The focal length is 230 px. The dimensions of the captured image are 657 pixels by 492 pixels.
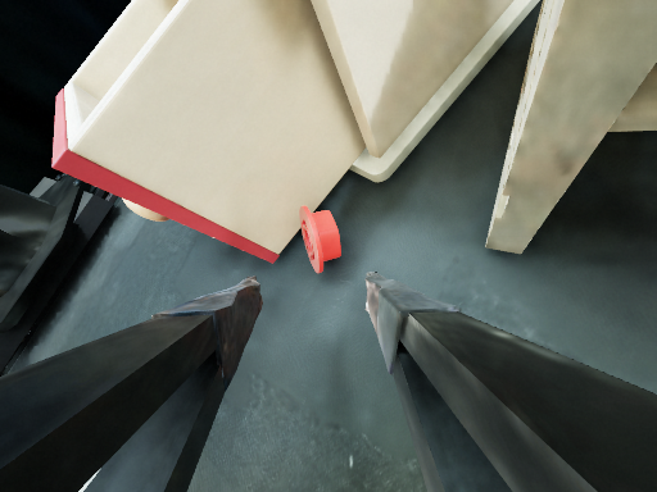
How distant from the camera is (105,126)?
63mm

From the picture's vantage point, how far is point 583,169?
9.4 cm

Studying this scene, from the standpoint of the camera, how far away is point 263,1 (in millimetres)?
70

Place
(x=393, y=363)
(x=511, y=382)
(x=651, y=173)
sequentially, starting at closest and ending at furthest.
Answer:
(x=511, y=382) < (x=393, y=363) < (x=651, y=173)

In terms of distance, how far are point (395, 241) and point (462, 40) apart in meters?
0.110

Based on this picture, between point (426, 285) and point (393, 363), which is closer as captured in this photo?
point (393, 363)

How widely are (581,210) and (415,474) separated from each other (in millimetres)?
115

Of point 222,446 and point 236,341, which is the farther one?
point 222,446

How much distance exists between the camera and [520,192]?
6.1cm

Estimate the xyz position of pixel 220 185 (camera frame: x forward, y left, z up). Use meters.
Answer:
(0.091, 0.043, 0.024)

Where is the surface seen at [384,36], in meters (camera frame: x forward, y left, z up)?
(0.089, -0.021, 0.081)

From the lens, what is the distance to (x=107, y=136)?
64mm

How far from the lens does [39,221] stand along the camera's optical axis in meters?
0.243

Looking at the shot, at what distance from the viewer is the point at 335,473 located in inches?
3.55

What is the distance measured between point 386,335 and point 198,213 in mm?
82

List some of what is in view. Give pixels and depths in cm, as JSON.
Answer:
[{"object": "red nut", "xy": [318, 236], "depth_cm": 10.1}]

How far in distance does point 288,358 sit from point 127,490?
0.255 feet

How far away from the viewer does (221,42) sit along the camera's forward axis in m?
0.069
